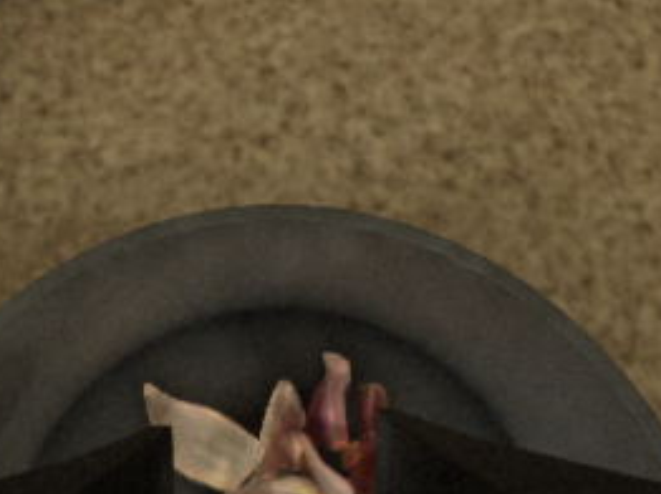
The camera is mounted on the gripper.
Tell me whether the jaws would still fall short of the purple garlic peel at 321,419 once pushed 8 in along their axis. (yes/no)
no
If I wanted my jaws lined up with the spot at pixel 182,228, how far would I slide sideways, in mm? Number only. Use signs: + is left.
20
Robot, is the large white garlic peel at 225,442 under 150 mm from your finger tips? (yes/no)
yes
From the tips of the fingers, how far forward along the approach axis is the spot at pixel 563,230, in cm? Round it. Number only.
14
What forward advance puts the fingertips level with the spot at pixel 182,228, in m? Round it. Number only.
0.05
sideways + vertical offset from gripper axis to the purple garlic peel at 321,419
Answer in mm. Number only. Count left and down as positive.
[-12, 49]
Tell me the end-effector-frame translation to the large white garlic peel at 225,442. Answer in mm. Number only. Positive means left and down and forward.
[15, 52, 98]
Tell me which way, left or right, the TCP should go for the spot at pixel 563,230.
right
